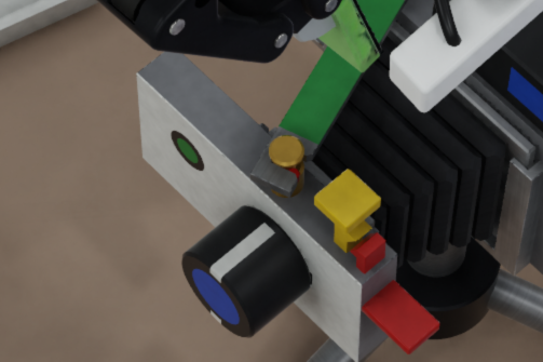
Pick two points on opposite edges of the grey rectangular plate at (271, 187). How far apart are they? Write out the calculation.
True size ≈ 12.6 cm
Endpoints: (145, 65), (428, 338)
Apparent size = √((428 - 145)² + (338 - 65)²) = 393 px
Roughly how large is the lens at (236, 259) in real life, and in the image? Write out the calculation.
True size ≈ 3.4 cm
Endpoints: (212, 229), (280, 312)
Apparent size = √((280 - 212)² + (312 - 229)²) = 107 px
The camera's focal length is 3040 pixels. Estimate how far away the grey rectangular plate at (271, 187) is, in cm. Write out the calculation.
Depth = focal length · true size / apparent size = 3040 · 12.6 / 393 = 97.5 cm
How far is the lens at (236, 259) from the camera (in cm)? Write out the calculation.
Depth = focal length · true size / apparent size = 3040 · 3.4 / 107 = 96.6 cm
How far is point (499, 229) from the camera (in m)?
1.00
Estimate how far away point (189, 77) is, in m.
0.97
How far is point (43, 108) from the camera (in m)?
1.17
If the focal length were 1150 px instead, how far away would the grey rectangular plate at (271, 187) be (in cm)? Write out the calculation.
Depth = focal length · true size / apparent size = 1150 · 12.6 / 393 = 36.9 cm
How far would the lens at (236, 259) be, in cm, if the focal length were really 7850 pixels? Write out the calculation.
Depth = focal length · true size / apparent size = 7850 · 3.4 / 107 = 249.4 cm
